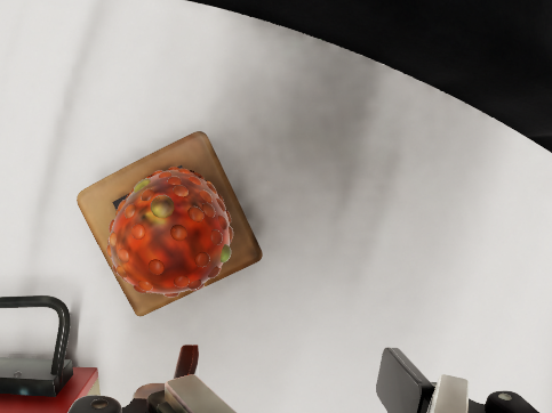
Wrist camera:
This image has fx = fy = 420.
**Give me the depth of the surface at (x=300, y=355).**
30.3 centimeters from the camera.

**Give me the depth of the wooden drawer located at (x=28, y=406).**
20.3 centimeters from the camera.

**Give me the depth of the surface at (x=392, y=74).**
29.8 centimeters from the camera.

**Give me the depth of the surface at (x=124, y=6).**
26.6 centimeters from the camera.

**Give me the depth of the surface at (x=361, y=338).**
31.0 centimeters from the camera.

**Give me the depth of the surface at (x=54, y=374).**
23.0 centimeters from the camera.

